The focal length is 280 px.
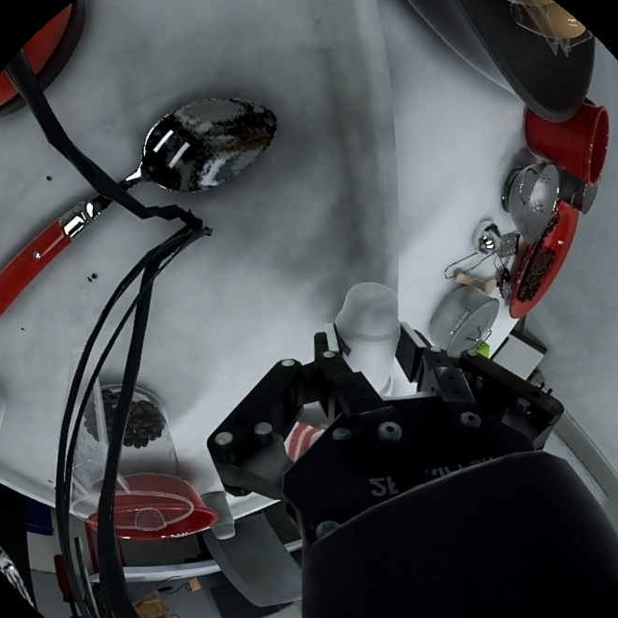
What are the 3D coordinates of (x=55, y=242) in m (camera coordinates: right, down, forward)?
(-0.116, -0.032, 0.086)

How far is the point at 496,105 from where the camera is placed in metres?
0.155

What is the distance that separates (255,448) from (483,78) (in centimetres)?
28.5

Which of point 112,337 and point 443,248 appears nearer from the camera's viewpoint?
point 112,337

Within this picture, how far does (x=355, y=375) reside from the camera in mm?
97

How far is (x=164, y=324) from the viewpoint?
0.152m

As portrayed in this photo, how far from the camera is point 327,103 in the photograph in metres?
0.116

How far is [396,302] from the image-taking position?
14.3 cm

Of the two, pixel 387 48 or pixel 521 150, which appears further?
pixel 521 150

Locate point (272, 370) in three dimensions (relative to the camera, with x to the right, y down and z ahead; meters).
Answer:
(-0.015, 0.026, 0.113)

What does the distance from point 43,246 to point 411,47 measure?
0.229m

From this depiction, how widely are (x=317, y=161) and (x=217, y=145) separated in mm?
55

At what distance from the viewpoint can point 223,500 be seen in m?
0.323

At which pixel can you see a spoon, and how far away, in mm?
(186,149), 101 mm

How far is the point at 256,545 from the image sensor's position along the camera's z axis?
0.963 metres

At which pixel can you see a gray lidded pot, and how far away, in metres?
[458, 312], 0.262 metres

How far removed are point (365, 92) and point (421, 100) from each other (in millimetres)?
70

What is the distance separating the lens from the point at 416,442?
7.2 cm
